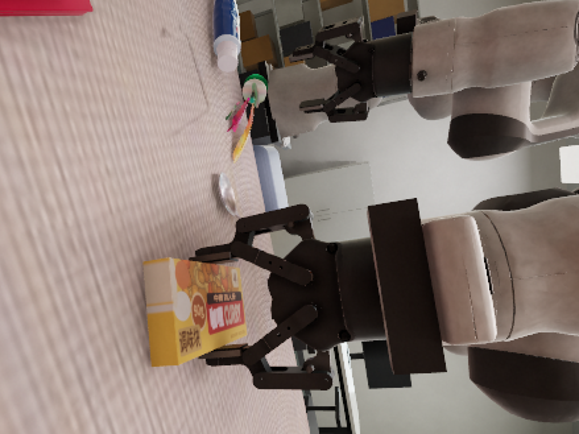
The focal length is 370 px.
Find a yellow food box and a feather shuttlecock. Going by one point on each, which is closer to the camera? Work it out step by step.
Yellow food box: at (185, 319), depth ≈ 25.2 cm
Feather shuttlecock: at (253, 83), depth ≈ 58.2 cm
Depths: 25.2 < 58.2
Closer to the camera: yellow food box
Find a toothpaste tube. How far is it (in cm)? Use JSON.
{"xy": [228, 16], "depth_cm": 47.6}
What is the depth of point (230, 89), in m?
0.54
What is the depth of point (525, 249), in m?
0.21
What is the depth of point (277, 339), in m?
0.27
